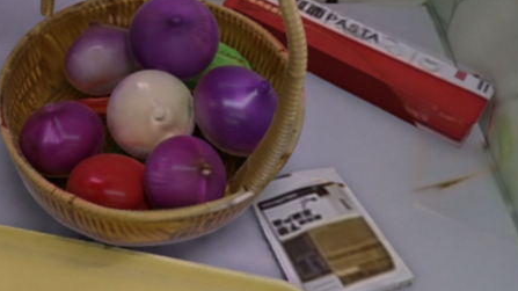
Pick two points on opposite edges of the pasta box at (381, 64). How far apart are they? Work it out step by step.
True span ≈ 7.3 cm
Edges: (364, 100), (394, 39)
Span in the image = √((394 − 364)² + (100 − 39)²) = 68 px
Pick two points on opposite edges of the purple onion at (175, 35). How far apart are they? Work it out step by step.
True span ≈ 8.0 cm
Edges: (130, 23), (218, 47)
Span in the image = √((218 − 130)² + (47 − 23)²) = 91 px
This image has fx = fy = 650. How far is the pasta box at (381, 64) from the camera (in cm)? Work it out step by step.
Depth = focal length × true span / span in the image = 650 × 7.3 / 68 = 69.8 cm
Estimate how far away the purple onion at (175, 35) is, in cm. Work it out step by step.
Depth = focal length × true span / span in the image = 650 × 8.0 / 91 = 57.1 cm
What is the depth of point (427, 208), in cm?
59.1
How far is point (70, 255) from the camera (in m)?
0.530
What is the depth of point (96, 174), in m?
0.503
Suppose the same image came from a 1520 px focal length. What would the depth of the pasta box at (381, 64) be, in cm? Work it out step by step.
Depth = focal length × true span / span in the image = 1520 × 7.3 / 68 = 163.2 cm
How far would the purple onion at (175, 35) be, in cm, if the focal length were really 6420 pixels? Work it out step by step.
Depth = focal length × true span / span in the image = 6420 × 8.0 / 91 = 564.4 cm
